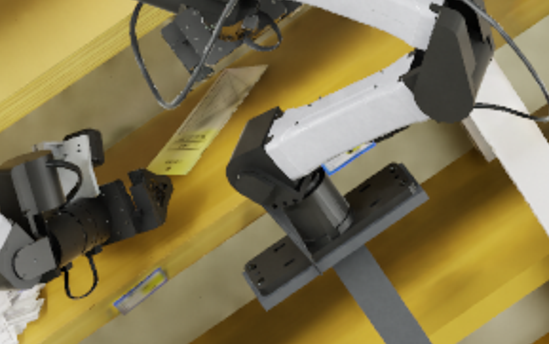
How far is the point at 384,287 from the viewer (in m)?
3.986

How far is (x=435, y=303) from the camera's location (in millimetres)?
4312

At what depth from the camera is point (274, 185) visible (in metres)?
3.888

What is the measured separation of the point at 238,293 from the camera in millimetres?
4549

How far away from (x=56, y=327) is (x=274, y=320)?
41.3 centimetres

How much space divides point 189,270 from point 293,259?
0.586 metres

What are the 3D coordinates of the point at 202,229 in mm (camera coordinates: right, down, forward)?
(-80, 63, 4135)

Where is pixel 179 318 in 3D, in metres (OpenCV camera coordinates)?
(-0.116, 0.179, 4.541)

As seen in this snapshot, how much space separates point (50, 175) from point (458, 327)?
545 millimetres

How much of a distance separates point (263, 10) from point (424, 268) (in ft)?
1.999

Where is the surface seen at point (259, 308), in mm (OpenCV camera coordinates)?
(-18, 166, 4513)

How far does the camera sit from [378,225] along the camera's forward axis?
3.934m

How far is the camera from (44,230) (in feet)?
13.203

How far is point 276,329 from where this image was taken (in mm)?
4454

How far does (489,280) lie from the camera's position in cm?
428.9

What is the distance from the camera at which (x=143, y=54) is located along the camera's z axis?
4.395m

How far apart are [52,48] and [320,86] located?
13.91 inches

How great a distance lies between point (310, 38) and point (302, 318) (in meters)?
0.343
